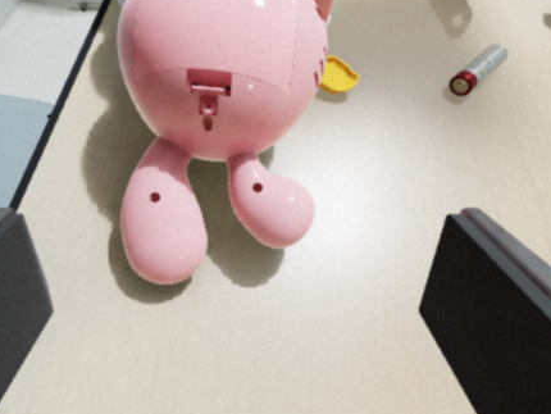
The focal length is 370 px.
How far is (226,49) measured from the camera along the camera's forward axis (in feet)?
0.397

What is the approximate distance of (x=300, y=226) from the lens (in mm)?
150

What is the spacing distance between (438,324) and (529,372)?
26mm

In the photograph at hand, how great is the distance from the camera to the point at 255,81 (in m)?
0.128

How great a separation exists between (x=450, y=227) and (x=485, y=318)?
1.8cm

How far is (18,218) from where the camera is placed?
7.1cm

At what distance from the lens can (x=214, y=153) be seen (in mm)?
149

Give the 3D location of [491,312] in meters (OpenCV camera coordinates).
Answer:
(0.036, 0.018, 0.069)

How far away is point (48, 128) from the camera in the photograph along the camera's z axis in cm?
17.8

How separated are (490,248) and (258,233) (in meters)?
0.093

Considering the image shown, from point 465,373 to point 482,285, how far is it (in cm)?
1.9

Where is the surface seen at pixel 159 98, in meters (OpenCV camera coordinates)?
(-0.044, -0.041, 0.130)

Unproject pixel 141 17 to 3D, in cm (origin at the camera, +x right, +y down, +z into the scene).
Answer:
(-4.9, -6.9, 12.4)

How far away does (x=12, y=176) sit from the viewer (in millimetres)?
567

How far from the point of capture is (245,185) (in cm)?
15.0

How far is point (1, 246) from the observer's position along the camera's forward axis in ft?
0.216
